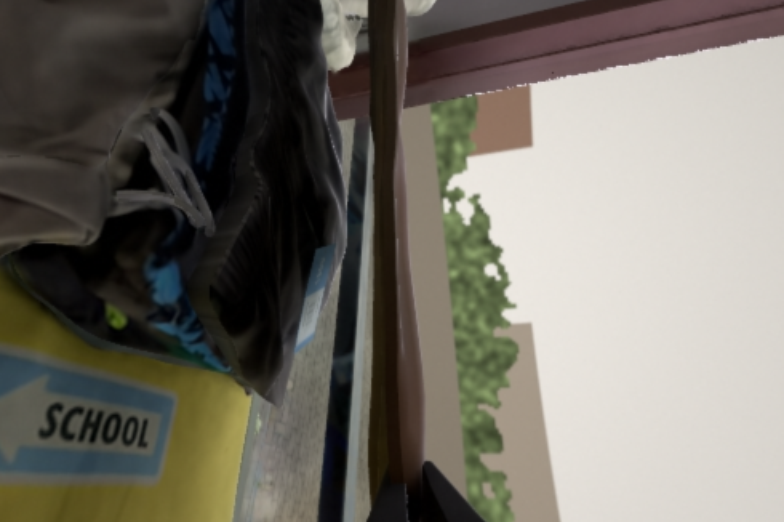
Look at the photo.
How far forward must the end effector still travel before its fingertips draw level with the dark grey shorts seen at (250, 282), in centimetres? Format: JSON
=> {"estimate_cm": 11}
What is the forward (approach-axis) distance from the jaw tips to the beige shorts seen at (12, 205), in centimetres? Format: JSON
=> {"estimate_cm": 8}
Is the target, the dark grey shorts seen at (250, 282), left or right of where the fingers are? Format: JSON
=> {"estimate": "left"}
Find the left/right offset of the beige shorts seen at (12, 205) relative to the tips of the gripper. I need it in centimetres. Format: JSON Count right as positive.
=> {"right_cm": -16}
